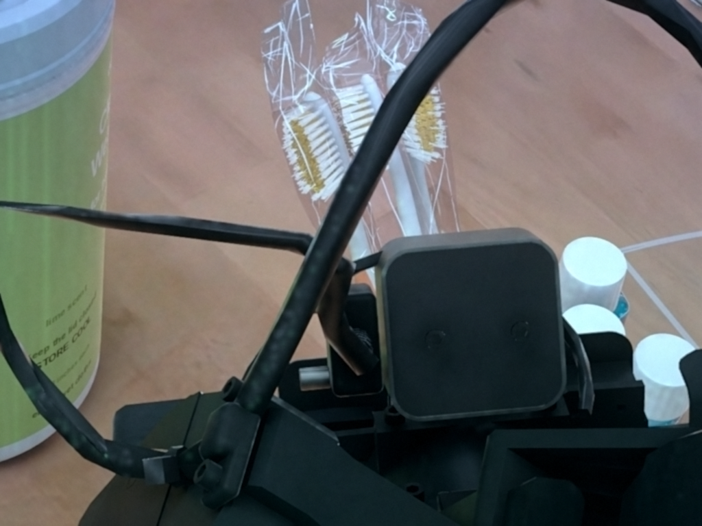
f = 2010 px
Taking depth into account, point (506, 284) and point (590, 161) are 37.9cm apart.
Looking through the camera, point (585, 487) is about 42.7cm away.
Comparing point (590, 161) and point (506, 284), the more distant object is point (590, 161).
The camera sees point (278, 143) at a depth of 82.8cm.
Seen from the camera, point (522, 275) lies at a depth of 47.3cm.
